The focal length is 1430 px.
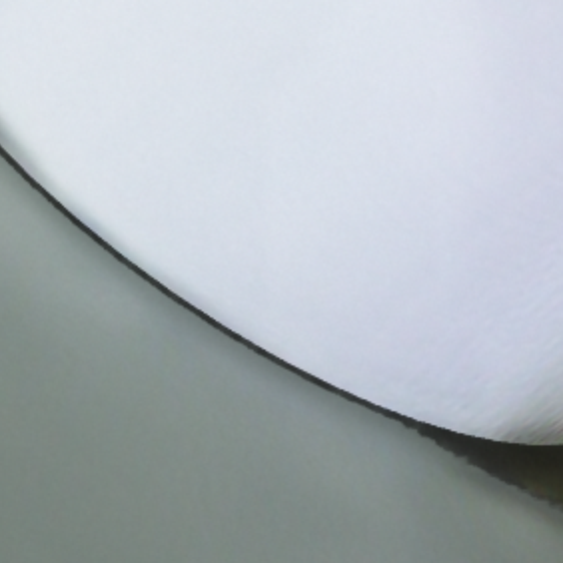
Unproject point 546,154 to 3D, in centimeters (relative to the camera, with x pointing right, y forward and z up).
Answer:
(3.0, 16.1, 1.4)

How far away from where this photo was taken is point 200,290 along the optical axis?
0.573ft

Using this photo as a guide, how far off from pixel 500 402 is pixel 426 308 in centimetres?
2.3

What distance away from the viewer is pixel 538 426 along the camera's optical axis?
199 millimetres

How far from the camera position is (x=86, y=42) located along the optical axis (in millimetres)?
167

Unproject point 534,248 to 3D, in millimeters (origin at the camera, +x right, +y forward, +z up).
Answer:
(30, 170, 4)

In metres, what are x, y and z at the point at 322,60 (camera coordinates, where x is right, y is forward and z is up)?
(0.004, 0.158, 0.024)

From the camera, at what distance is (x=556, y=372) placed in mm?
188

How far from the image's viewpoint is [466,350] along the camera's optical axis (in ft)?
0.59

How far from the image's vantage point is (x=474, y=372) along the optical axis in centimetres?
18.4

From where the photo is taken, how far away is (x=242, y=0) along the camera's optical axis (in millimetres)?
158

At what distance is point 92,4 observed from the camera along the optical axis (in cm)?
16.6

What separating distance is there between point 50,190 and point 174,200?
0.052 feet

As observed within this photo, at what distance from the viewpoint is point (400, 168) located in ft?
0.53
